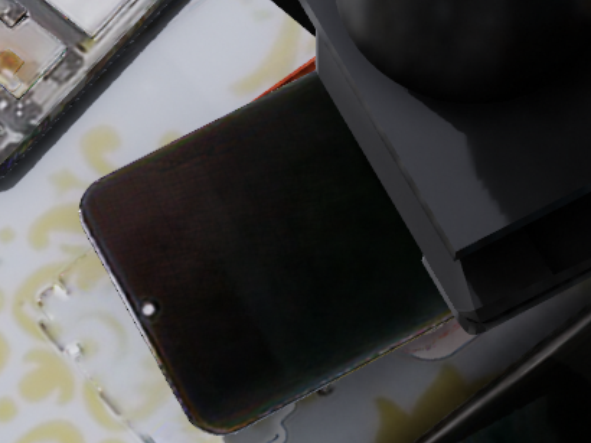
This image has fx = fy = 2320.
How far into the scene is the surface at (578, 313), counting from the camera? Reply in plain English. 0.592 metres or so.
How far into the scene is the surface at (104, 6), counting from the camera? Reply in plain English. 0.626 metres or so.
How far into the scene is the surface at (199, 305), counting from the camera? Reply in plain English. 0.561 metres or so.
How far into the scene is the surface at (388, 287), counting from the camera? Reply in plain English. 0.562 metres or so.
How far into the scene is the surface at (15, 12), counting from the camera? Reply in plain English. 0.626 metres or so.
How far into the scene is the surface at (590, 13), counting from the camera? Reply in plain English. 0.455 metres or so.
